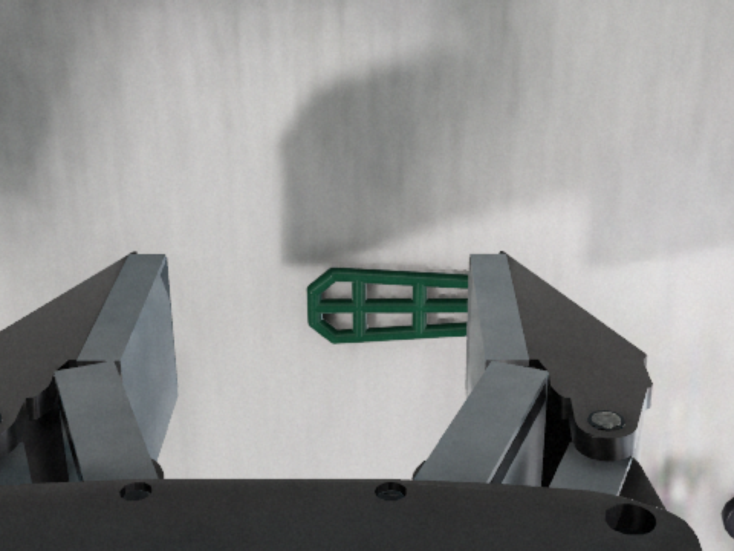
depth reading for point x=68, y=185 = 229 mm
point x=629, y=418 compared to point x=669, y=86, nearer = point x=629, y=418
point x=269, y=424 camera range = 251 mm
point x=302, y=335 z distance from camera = 242 mm
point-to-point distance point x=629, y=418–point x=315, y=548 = 59 mm
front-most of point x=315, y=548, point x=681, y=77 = point x=315, y=548
